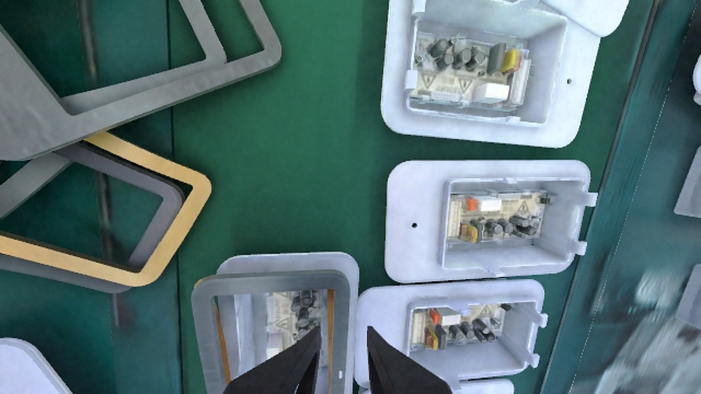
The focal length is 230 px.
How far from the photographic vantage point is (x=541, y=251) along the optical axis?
0.22 meters

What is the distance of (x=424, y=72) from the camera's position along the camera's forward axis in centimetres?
17.2

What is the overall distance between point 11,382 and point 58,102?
19.3 cm

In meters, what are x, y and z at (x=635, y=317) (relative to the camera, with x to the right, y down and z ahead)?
(0.353, 0.150, 0.279)

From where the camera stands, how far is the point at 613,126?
22.4cm

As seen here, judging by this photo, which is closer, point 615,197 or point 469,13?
point 469,13

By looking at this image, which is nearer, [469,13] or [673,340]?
[469,13]

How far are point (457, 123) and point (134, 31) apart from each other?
8.91 inches

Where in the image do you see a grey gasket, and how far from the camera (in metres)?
[206,339], 0.144 metres

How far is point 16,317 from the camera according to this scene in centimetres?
16.8

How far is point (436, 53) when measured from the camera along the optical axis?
0.529 feet

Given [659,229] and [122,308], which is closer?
[122,308]

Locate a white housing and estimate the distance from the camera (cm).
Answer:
(493, 241), 21.5 cm

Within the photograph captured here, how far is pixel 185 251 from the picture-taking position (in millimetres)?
181

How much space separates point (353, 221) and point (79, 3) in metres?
0.23

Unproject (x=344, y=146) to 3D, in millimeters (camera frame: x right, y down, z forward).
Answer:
(-5, -42, 185)

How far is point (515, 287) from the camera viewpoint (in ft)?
0.67

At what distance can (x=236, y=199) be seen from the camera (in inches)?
7.07

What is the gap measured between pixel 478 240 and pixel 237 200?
20.5 centimetres
